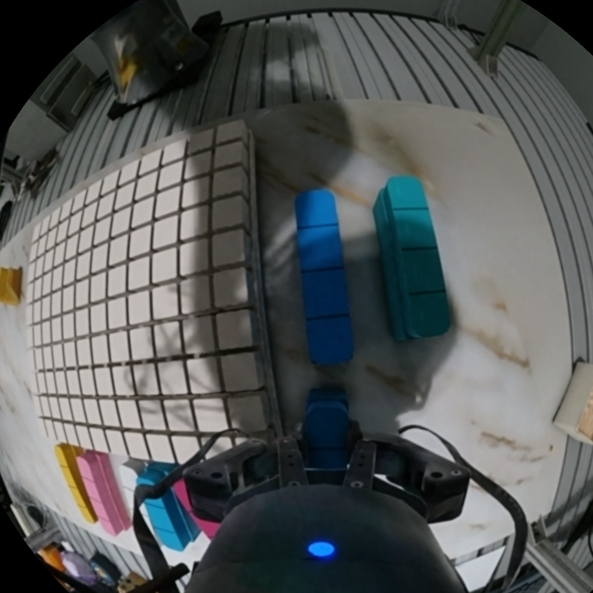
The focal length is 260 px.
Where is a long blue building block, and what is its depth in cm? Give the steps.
Pixel: (324, 270)
Endpoints: (301, 279), (344, 274)
Span in pixels = √((344 − 301)² + (279 − 274)²) = 43 px
Actual span ≈ 2.9 cm
Distance = focal length × actual span / span in pixels = 260 × 2.9 / 43 = 17.5 cm
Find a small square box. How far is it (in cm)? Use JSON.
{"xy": [590, 410], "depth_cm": 18.7}
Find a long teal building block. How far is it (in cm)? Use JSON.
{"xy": [418, 240], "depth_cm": 17.1}
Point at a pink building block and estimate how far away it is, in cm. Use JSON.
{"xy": [92, 461], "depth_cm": 18.6}
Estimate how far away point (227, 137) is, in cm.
18.6
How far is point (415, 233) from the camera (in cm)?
17.1
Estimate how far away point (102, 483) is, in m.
0.188
